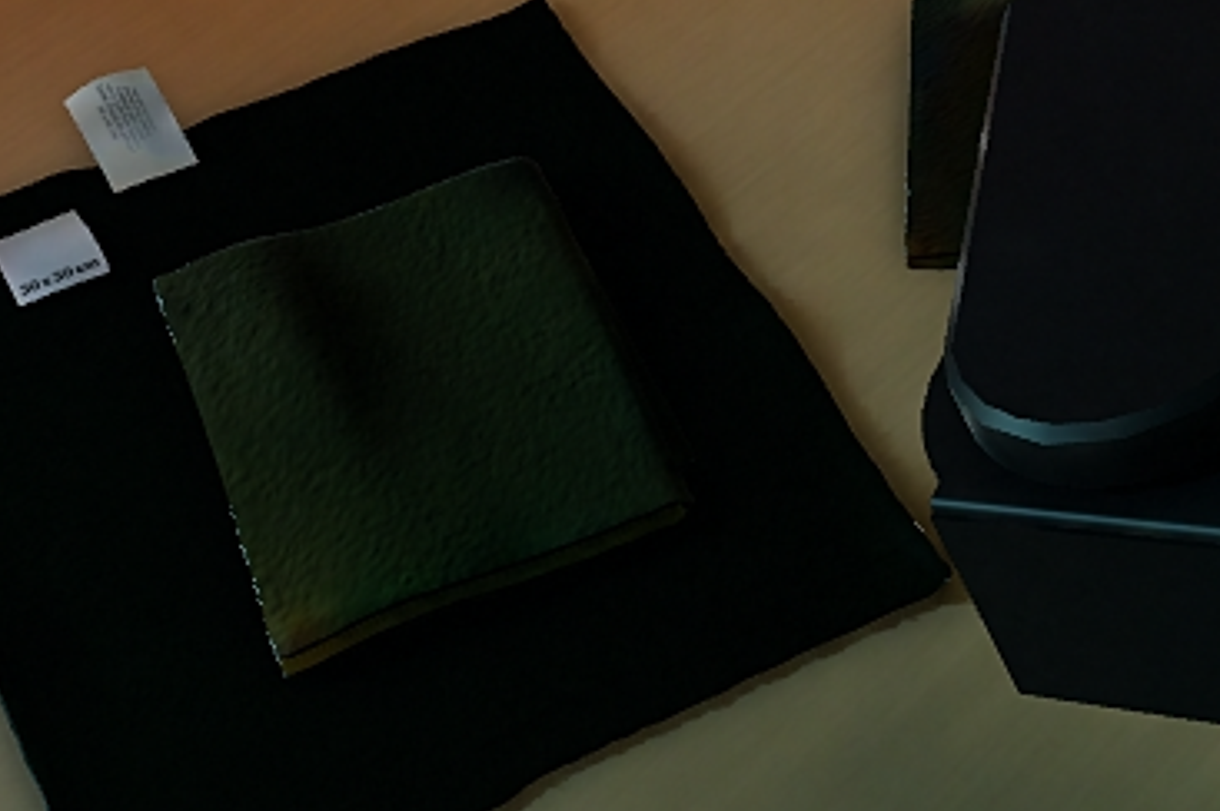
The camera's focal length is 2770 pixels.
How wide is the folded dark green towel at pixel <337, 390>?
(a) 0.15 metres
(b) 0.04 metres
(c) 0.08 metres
(a) 0.15 metres
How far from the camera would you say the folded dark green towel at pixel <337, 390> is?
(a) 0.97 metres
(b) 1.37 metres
(a) 0.97 metres
